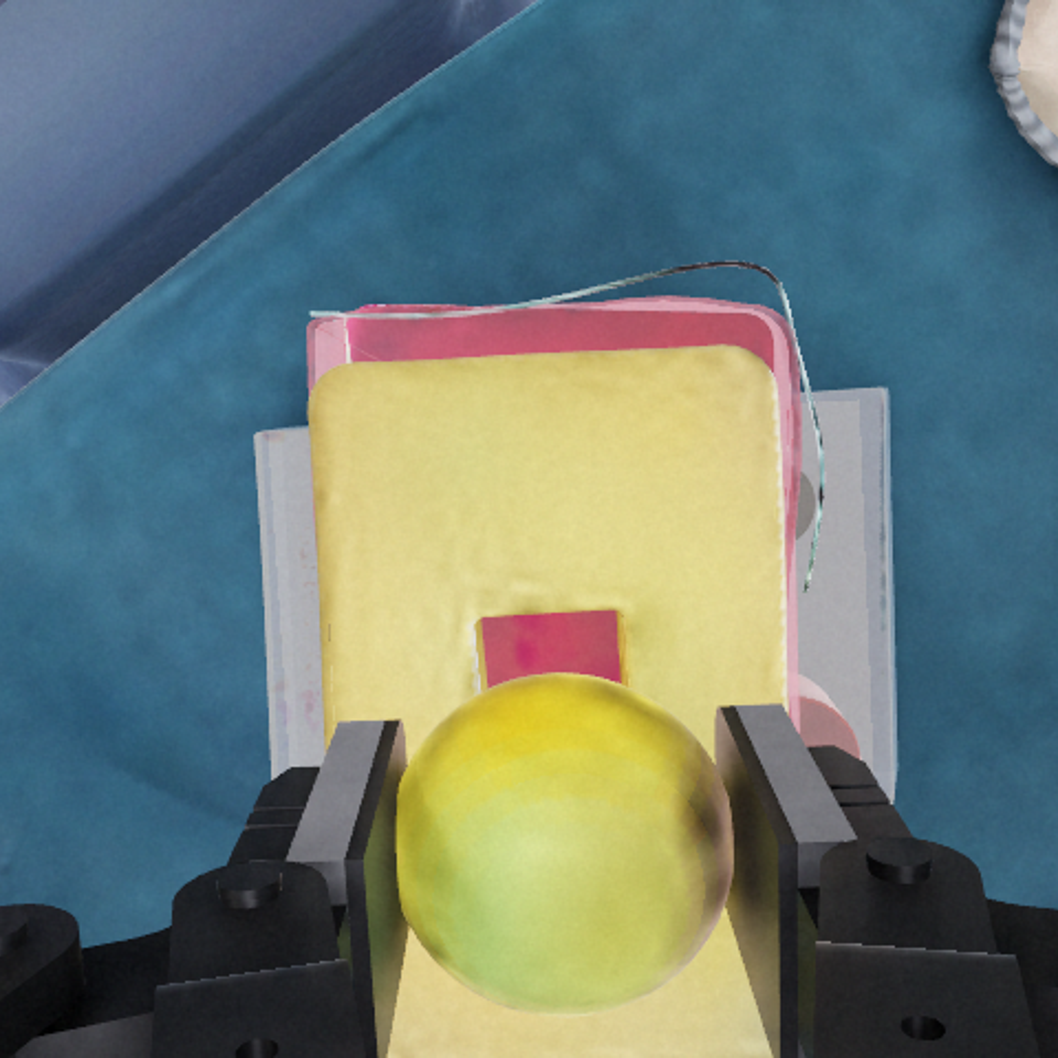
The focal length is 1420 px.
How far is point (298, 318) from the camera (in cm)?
29.4
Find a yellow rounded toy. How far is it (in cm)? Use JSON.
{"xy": [591, 814], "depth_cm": 13.3}
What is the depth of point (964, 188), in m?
0.289
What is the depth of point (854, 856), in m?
0.112
